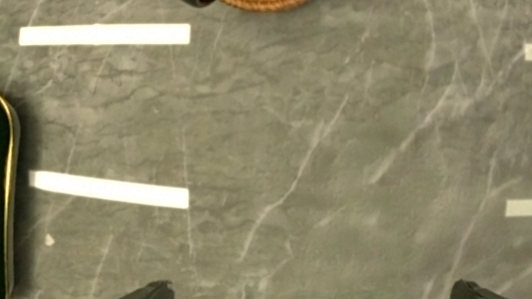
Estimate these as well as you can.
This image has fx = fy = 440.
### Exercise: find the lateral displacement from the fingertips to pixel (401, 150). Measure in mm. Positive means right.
+59

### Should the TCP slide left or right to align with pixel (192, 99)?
left

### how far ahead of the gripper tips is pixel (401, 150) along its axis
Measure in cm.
15.2

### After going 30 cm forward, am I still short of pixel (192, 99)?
no

